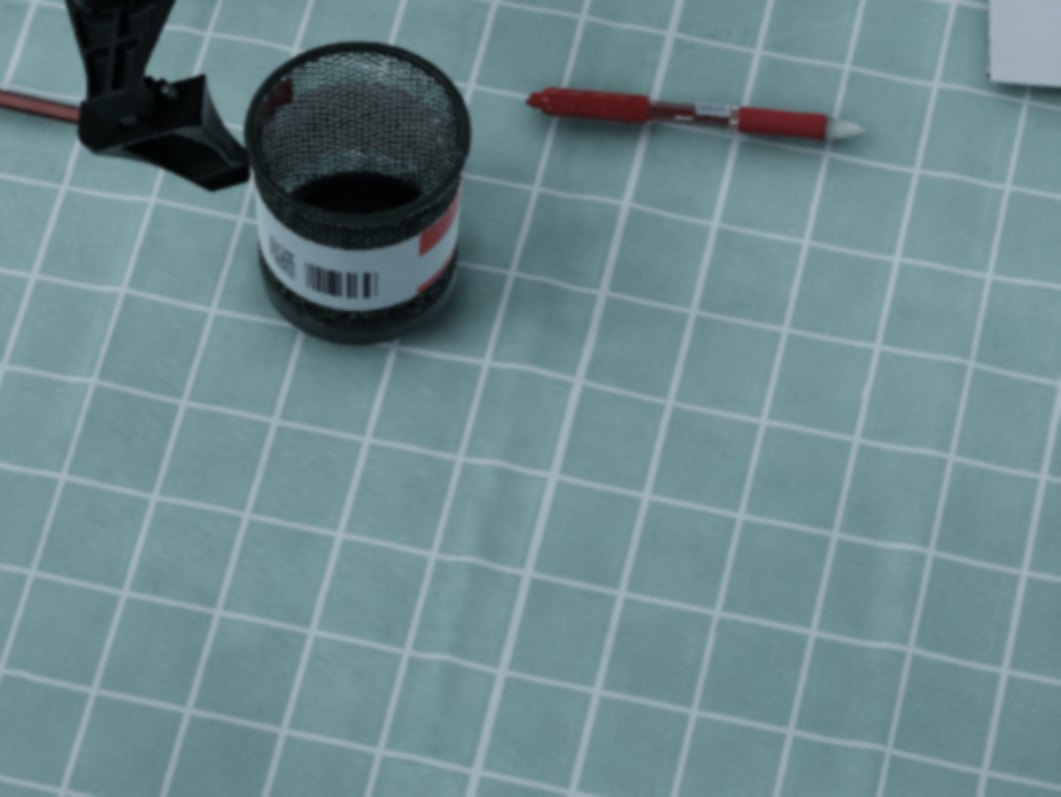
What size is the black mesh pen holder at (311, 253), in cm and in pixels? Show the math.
Real size ≈ 12.8 cm
Edge pixels: (358, 40), (358, 344)
Size in pixels = 344 - 40 = 304 px
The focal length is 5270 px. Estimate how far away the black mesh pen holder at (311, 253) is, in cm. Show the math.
Depth = focal length × real size / size in pixels = 5270 × 12.8 / 304 = 221.9 cm
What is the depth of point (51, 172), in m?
2.264
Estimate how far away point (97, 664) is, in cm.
212.0
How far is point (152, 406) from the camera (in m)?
2.192
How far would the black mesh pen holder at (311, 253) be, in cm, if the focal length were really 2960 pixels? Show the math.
Depth = focal length × real size / size in pixels = 2960 × 12.8 / 304 = 124.6 cm
